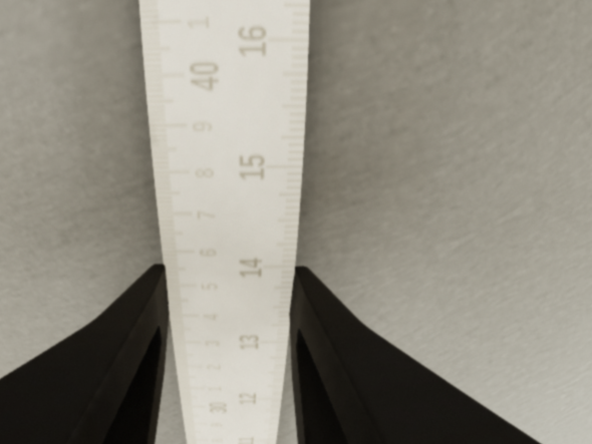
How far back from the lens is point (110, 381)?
About 6.4 cm
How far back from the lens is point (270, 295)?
About 11.6 cm
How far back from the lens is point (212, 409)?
About 14.1 cm
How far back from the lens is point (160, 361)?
About 10.2 cm
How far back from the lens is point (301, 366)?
About 10.3 cm
